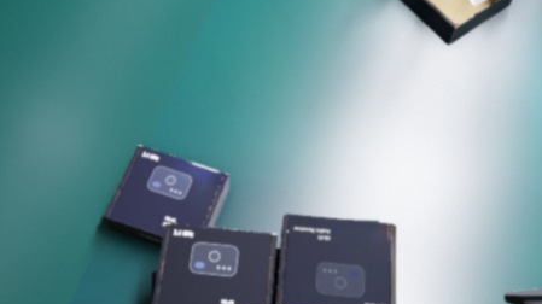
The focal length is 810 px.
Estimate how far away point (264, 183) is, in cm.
90.3
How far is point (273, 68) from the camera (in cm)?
98.0
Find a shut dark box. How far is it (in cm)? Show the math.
Position in the image: (203, 264)
Endpoints: (157, 275), (272, 287)
Size in the image = sqrt((272 - 157)**2 + (287 - 275)**2) = 116 px
Physical size ~ 10.6 cm
Distance = focal length * physical size / size in the image = 810 * 10.6 / 116 = 74.0 cm
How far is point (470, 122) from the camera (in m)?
0.941
